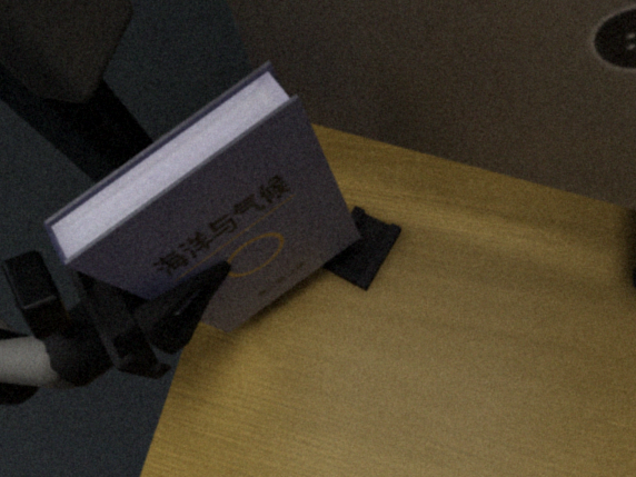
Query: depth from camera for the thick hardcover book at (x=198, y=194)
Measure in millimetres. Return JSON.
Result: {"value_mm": 320}
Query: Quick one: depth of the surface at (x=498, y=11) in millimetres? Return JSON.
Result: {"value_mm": 292}
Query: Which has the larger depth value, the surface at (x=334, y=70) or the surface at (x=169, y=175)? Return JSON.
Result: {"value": "surface at (x=334, y=70)"}
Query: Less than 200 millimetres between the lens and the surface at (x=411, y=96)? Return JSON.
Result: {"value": false}
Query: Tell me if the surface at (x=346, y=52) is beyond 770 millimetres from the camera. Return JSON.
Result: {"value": false}
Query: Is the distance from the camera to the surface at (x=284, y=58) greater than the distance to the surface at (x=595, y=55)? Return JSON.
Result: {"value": true}
